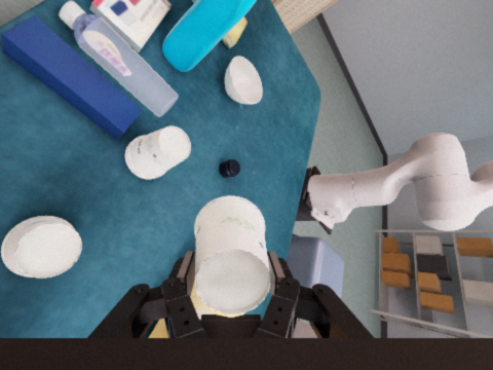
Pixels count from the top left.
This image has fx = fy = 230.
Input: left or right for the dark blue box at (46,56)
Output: Left.
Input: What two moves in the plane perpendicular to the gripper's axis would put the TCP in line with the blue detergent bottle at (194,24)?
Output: Left 6.2 cm, then up 28.5 cm.
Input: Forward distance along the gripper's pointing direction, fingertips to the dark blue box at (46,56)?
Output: 14.9 cm.
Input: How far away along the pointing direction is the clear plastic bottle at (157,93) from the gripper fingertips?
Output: 23.2 cm.
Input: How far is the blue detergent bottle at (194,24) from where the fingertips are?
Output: 39.5 cm.
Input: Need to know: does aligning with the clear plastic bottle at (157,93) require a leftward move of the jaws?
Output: Yes.
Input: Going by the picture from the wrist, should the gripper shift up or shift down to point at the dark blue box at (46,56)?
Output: Up.
